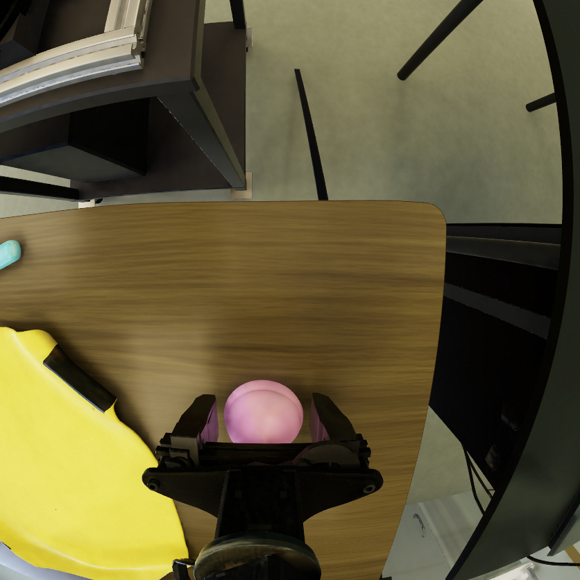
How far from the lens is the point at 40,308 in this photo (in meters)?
0.17

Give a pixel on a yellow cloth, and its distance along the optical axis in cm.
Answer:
(40, 420), 18.6 cm

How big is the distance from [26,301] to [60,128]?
346 millimetres

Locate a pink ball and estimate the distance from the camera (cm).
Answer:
(269, 420), 15.5 cm

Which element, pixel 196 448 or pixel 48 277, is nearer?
pixel 196 448

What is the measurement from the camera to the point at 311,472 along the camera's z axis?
0.394 ft

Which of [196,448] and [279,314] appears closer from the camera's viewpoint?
[196,448]

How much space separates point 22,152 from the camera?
365 mm

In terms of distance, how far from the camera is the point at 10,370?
178mm

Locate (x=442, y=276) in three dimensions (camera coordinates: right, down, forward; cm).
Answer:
(9.2, -0.8, 18.7)

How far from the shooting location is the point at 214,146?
1.160 ft

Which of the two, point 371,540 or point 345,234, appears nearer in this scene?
point 345,234

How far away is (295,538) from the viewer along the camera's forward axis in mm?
81

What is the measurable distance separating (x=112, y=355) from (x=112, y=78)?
171 mm

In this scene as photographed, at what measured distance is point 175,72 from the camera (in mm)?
157

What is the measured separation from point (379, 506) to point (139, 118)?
0.78 m

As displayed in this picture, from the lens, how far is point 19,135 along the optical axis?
359mm

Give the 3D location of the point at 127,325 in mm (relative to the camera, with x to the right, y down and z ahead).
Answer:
(-95, 21, 180)
